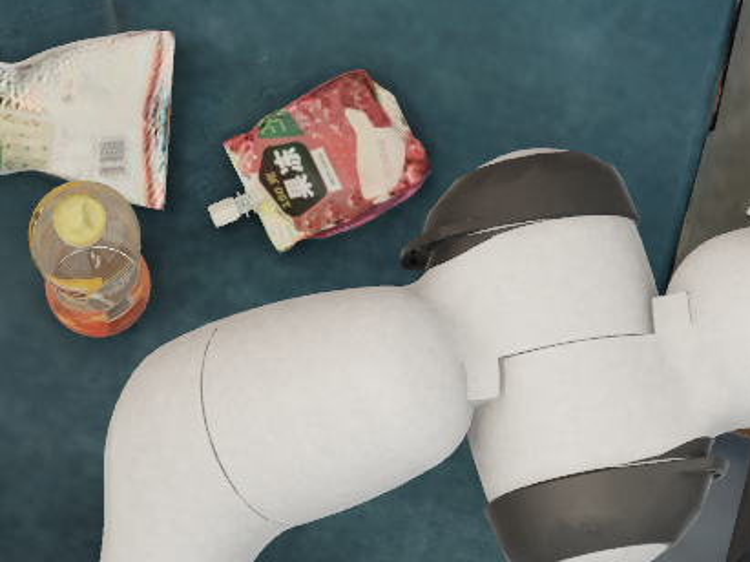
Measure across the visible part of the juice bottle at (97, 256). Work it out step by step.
True size ≈ 6.1 cm
Opposite edges: (40, 271), (140, 246)
Size in the image = sqrt((140 - 40)^2 + (271 - 246)^2) = 103 px
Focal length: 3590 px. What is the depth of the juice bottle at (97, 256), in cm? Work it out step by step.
Distance = focal length * true size / size in the image = 3590 * 6.1 / 103 = 212.6 cm
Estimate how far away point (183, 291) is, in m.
2.333
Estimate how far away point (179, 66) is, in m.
2.367
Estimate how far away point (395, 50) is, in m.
2.382
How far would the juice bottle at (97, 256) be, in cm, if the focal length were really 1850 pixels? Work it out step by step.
Distance = focal length * true size / size in the image = 1850 * 6.1 / 103 = 109.6 cm
